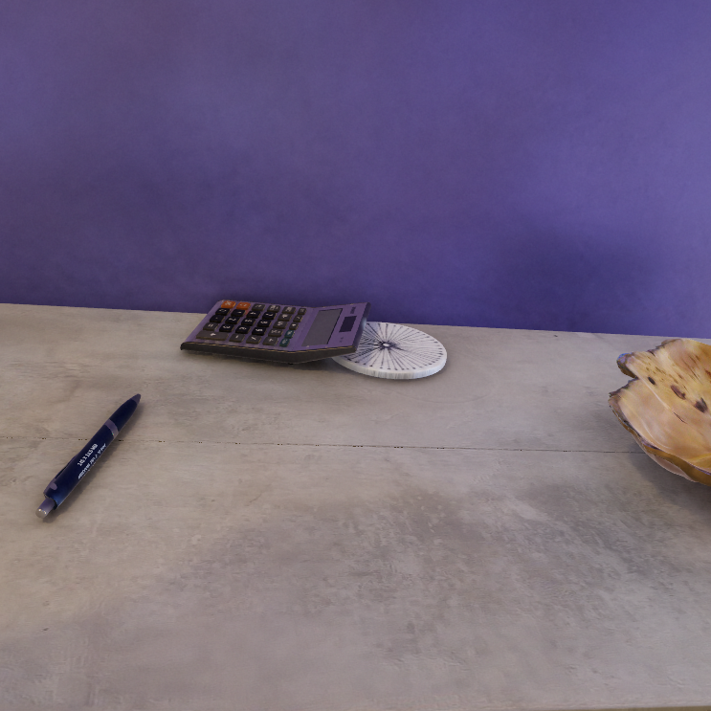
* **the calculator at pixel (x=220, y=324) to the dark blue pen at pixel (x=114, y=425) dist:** 7.1 inches.
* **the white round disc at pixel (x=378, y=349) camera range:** 26.8 inches.
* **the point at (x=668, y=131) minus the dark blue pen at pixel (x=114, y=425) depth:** 9.0 inches.
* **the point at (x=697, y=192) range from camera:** 30.7 inches.
